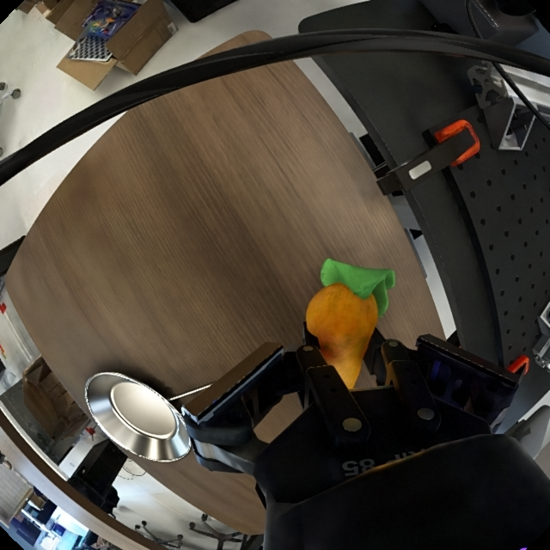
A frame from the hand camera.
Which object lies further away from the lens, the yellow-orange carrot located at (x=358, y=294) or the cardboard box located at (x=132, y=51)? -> It would be the cardboard box.
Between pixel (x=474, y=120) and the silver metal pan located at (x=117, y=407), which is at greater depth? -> My answer is the silver metal pan located at (x=117, y=407).
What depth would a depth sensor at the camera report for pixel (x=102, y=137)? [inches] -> Depth: 6.9 in.
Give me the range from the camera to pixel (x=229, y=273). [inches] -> It's about 7.9 in away.
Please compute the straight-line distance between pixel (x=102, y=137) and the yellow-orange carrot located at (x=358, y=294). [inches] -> Around 9.8 in.
